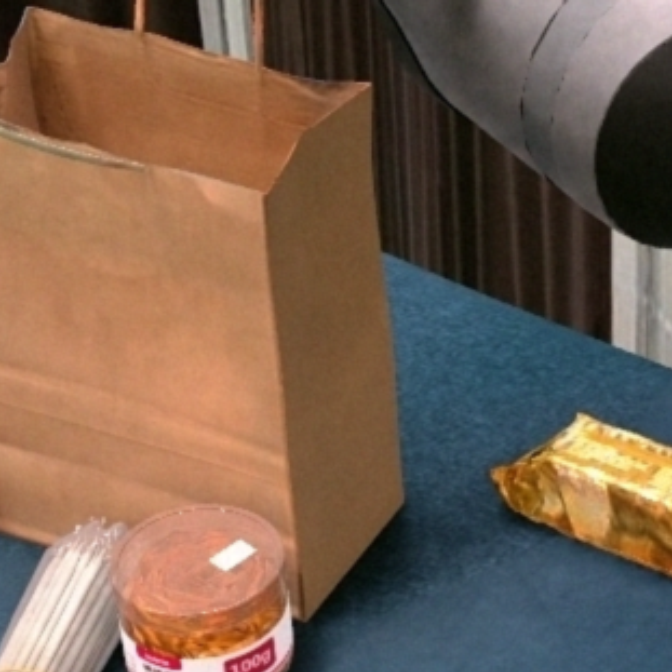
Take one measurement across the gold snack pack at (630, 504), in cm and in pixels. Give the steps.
Actual size ~ 6.0 cm
Opposite edges: (612, 552), (654, 443)
Size in pixels = sqrt((654 - 612)**2 + (552 - 443)**2) = 117 px
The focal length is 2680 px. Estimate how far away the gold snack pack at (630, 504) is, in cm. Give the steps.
Depth = focal length * actual size / size in pixels = 2680 * 6.0 / 117 = 137.4 cm
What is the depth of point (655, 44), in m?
0.886
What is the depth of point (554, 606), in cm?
134.4
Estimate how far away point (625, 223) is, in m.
0.915
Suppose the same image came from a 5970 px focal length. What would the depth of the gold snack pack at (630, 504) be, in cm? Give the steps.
Depth = focal length * actual size / size in pixels = 5970 * 6.0 / 117 = 306.2 cm
